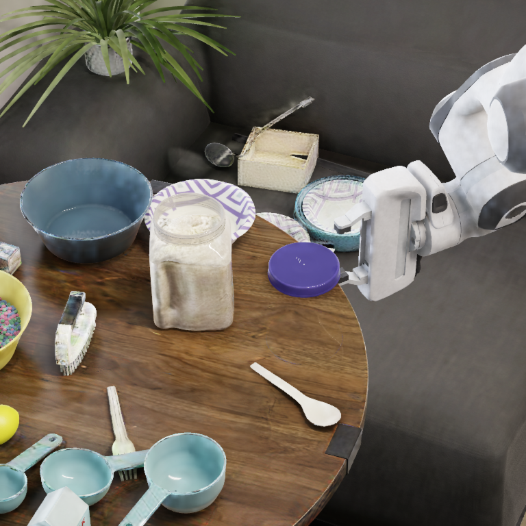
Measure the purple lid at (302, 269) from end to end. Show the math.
Physical size ~ 9.4 cm
Opposite edges: (267, 269), (340, 269)
Size in pixels = 340 - 267 = 73 px
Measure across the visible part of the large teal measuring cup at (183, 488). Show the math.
Physical size ~ 8.2 cm
Opposite edges: (145, 474), (213, 500)
Size in pixels = sqrt((213 - 145)**2 + (500 - 474)**2) = 73 px
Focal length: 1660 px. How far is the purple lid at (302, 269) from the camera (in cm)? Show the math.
Depth = focal length * physical size / size in pixels = 1660 * 9.4 / 73 = 213.8 cm
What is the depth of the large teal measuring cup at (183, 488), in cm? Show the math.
Depth = focal length * physical size / size in pixels = 1660 * 8.2 / 73 = 186.5 cm
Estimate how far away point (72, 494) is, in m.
1.793
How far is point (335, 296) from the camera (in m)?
2.130
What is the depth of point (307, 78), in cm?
331.4
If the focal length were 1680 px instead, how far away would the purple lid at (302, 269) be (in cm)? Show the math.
Depth = focal length * physical size / size in pixels = 1680 * 9.4 / 73 = 216.3 cm
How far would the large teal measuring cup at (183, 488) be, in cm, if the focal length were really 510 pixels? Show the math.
Depth = focal length * physical size / size in pixels = 510 * 8.2 / 73 = 57.3 cm
